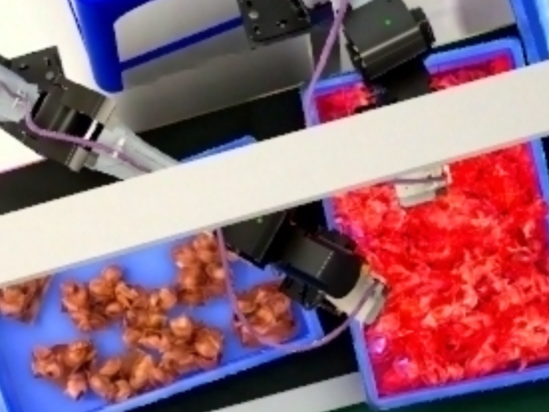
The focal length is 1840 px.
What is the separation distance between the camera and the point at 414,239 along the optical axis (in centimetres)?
238.6

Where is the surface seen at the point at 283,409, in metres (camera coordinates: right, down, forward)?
(0.012, 0.268, 2.430)

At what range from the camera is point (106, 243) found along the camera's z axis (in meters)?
1.383

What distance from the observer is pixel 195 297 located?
2.413 meters

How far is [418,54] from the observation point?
1.970 meters

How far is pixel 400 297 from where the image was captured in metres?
2.372

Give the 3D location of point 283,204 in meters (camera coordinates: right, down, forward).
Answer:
(0.007, -0.001, 1.379)

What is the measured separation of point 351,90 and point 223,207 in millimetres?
1036

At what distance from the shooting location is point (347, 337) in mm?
2435

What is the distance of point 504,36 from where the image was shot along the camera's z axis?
2462 millimetres

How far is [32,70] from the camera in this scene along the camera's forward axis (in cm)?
247.6

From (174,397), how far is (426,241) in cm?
39.0

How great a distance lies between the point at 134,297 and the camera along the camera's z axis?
7.921 feet

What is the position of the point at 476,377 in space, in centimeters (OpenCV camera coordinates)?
(25.8, 21.9, 237.9)
